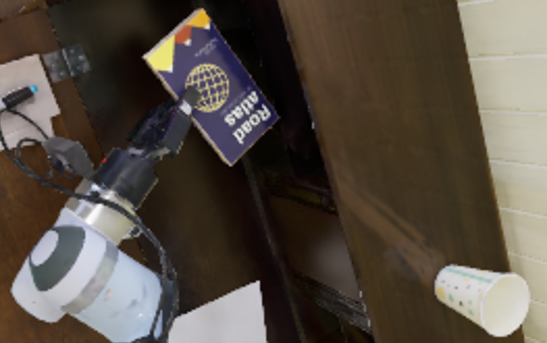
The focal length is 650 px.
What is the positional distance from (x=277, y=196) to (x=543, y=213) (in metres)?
0.408

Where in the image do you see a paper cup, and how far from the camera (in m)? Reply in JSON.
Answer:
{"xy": [471, 296], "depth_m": 0.932}

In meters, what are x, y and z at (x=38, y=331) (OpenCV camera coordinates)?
(-0.373, 0.254, 0.978)

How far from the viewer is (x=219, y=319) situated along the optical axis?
1122 millimetres

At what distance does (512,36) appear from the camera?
93.8 cm

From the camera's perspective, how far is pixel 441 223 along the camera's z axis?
999mm

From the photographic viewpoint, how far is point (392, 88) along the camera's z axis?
3.024 ft

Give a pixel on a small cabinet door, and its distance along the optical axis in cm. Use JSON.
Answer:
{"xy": [321, 238], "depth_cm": 102.1}

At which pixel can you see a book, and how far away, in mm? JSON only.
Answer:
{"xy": [188, 61], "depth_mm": 865}

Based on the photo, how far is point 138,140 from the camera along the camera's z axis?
0.862m

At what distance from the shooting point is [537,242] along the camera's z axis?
3.445 ft

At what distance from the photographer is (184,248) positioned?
1075 mm

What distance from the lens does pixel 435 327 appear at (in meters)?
1.022

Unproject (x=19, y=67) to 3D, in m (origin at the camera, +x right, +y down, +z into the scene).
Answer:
(-0.368, -0.149, 0.908)
